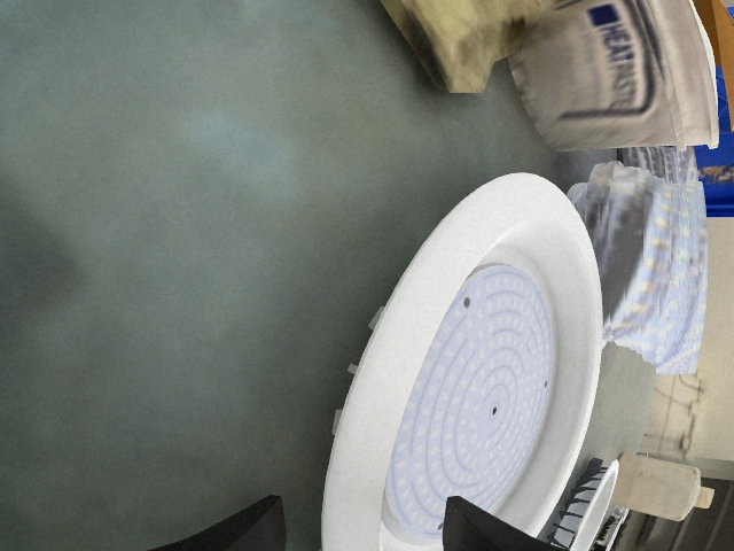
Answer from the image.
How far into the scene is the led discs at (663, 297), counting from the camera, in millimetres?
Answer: about 125 millimetres
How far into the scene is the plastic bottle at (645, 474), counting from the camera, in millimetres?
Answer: about 381 millimetres
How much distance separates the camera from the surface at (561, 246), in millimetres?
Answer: about 125 millimetres
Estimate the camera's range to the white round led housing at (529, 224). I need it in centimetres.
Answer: about 10.1 centimetres
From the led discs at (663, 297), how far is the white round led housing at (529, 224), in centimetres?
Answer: about 9.2 centimetres
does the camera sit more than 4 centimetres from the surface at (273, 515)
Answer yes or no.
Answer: yes
